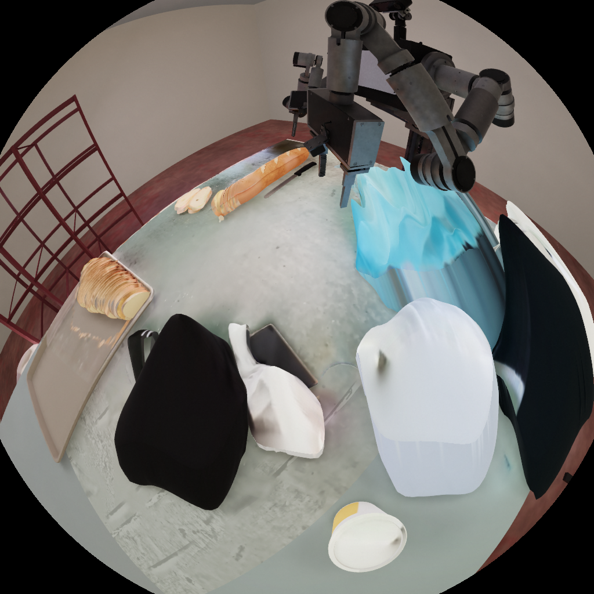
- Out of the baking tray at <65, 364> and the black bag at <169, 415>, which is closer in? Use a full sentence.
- In the comparison between the baking tray at <65, 364> and the black bag at <169, 415>, the closer to the camera is the black bag.
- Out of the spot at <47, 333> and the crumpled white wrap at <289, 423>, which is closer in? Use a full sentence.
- In the comparison between the spot at <47, 333> and the crumpled white wrap at <289, 423>, the closer to the camera is the crumpled white wrap at <289, 423>.
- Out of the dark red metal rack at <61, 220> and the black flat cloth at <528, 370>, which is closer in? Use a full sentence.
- In the comparison between the dark red metal rack at <61, 220> and the black flat cloth at <528, 370>, the closer to the camera is the black flat cloth.
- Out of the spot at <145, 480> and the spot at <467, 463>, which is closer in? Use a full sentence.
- In the comparison between the spot at <145, 480> and the spot at <467, 463>, the closer to the camera is the spot at <467, 463>.
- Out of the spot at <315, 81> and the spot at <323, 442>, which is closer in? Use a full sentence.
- In the comparison between the spot at <315, 81> and the spot at <323, 442>, the closer to the camera is the spot at <323, 442>.
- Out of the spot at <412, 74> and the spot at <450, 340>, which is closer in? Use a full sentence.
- In the comparison between the spot at <412, 74> and the spot at <450, 340>, the closer to the camera is the spot at <412, 74>.
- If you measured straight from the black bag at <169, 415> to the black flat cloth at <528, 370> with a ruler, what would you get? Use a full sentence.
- The distance separating the black bag at <169, 415> and the black flat cloth at <528, 370> is roughly 0.62 metres.
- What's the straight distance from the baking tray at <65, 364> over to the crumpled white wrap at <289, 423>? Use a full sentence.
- Taking depth into account, the baking tray at <65, 364> and the crumpled white wrap at <289, 423> are 0.72 metres apart.
